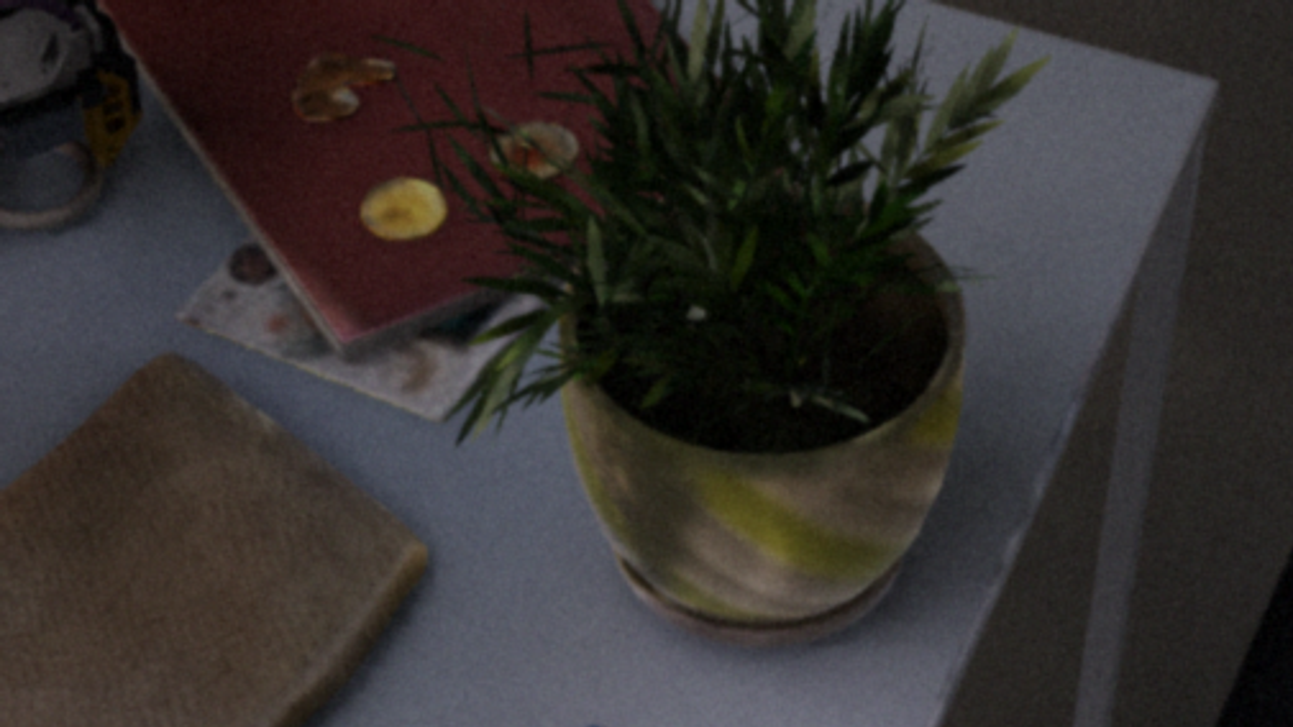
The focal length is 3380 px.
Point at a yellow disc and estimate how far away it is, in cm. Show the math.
Position in the image: (416, 218)
Endpoints: (361, 209), (448, 209)
Size in pixels = 448 - 361 = 87 px
Physical size: about 4.4 cm
Distance from the camera = focal length * physical size / size in pixels = 3380 * 4.4 / 87 = 170.9 cm
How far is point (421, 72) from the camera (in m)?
1.796
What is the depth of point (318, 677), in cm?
152.3
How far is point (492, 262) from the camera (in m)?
1.702
